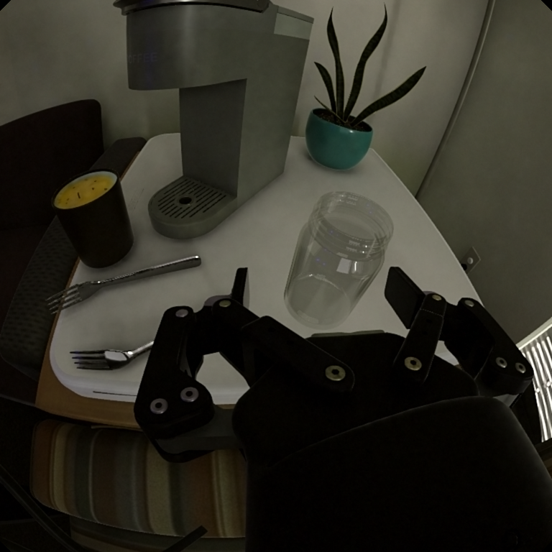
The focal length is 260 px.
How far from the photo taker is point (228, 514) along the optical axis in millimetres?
186

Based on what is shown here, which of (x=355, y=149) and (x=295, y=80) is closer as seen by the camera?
(x=295, y=80)

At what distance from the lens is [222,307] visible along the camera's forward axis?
0.350 ft

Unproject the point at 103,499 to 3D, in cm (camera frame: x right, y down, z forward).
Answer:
(-18.6, 24.1, 16.6)

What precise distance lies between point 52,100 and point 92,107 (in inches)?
9.74

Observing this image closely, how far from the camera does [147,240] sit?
32.6cm

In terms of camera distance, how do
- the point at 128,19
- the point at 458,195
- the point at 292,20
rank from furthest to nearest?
the point at 458,195, the point at 292,20, the point at 128,19

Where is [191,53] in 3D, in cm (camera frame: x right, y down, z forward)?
(-7.3, -19.1, 16.2)

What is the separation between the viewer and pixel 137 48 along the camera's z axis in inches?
5.82

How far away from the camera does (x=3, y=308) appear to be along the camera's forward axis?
425 mm

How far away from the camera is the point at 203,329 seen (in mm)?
104

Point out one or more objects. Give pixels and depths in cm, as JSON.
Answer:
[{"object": "plant", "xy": [337, 145], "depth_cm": 45.2}, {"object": "clear glass jar", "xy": [336, 269], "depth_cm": 20.2}, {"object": "drip tray grate", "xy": [189, 205], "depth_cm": 33.9}, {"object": "gray coffee maker", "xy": [213, 41], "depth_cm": 16.3}, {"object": "coffee maker drip tray", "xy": [210, 221], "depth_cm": 33.3}, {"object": "coffee maker water tank", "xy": [295, 26], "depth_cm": 23.4}]

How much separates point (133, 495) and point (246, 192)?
0.423 meters

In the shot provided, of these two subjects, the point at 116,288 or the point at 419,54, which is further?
the point at 419,54

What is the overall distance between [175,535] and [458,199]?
115.6 cm

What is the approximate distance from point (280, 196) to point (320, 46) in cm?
57.9

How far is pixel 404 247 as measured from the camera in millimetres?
387

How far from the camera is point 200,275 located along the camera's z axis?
0.989 ft
